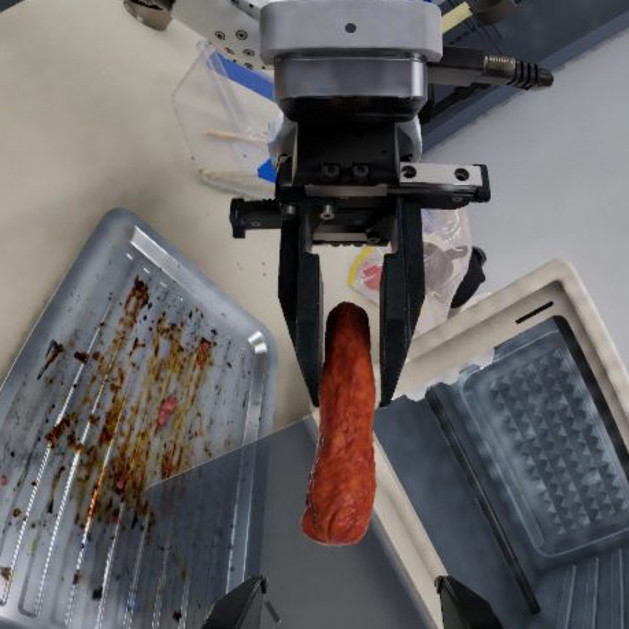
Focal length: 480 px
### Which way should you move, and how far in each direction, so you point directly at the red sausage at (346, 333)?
left by 0.001 m, up by 0.044 m

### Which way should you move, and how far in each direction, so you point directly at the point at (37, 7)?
left by 0.245 m, up by 0.267 m

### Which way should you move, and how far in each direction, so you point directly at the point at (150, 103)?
left by 0.156 m, up by 0.170 m

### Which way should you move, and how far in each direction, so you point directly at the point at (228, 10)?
left by 0.055 m, up by 0.184 m

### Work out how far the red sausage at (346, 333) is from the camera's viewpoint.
0.172 m

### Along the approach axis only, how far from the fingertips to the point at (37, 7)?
0.255 m

